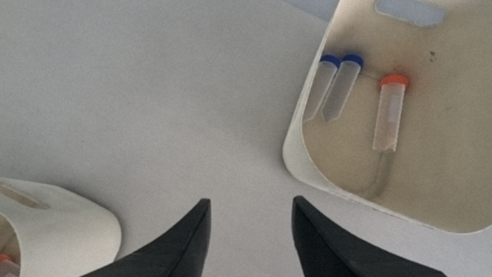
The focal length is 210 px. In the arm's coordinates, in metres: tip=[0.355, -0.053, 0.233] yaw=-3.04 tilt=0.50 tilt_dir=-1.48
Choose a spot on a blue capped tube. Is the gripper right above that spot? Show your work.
Blue capped tube: at (347, 73)
Spot straight below the gripper: (247, 197)
Gap right in the image ≈ 0.152 m
Gap up in the image ≈ 0.182 m
Image right, in the arm's axes = (cos(yaw), sin(yaw)) = (cos(-3.04), sin(-3.04)) = (-0.995, -0.101)
Image up, in the arm's axes = (-sin(yaw), cos(yaw)) = (0.101, -0.995)
Move = gap right · image right + gap up · image up = 0.152 · (-0.995, -0.101) + 0.182 · (0.101, -0.995) = (-0.133, -0.196) m
New position = tip + move = (0.355, -0.053) + (-0.133, -0.196) = (0.222, -0.249) m
Distance to move = √((-0.133)² + (-0.196)²) = 0.237 m
Lined up (within 0.02 m)? 0.237 ≥ 0.02, so no
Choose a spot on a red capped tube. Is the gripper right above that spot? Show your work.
Red capped tube: at (388, 105)
Spot straight below the gripper: (247, 197)
Gap right in the image ≈ 0.208 m
Gap up in the image ≈ 0.131 m
Image right, in the arm's axes = (cos(yaw), sin(yaw)) = (cos(-3.04), sin(-3.04)) = (-0.995, -0.101)
Image up, in the arm's axes = (-sin(yaw), cos(yaw)) = (0.101, -0.995)
Move = gap right · image right + gap up · image up = 0.208 · (-0.995, -0.101) + 0.131 · (0.101, -0.995) = (-0.194, -0.151) m
New position = tip + move = (0.355, -0.053) + (-0.194, -0.151) = (0.161, -0.204) m
Distance to move = √((-0.194)² + (-0.151)²) = 0.246 m
Lined up (within 0.02 m)? 0.246 ≥ 0.02, so no
